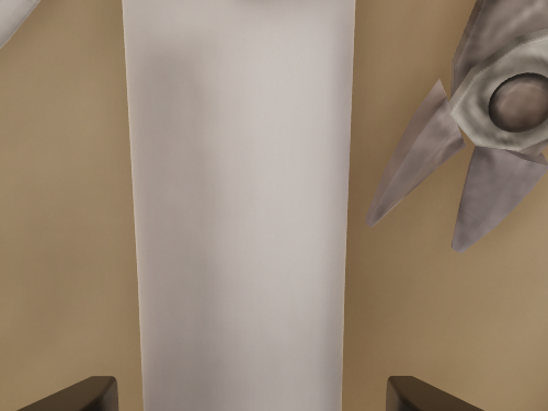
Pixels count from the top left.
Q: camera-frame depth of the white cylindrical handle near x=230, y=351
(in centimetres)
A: Estimated at 14.7 cm.
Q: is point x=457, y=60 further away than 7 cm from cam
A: yes
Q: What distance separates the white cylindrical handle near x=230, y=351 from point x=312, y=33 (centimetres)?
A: Just about 4.5 cm.
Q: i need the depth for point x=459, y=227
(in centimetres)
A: Looks like 16.4 cm.
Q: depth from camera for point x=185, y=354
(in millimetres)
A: I'd estimate 149 mm.
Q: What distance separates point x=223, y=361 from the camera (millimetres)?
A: Point x=223, y=361 sits about 147 mm away.
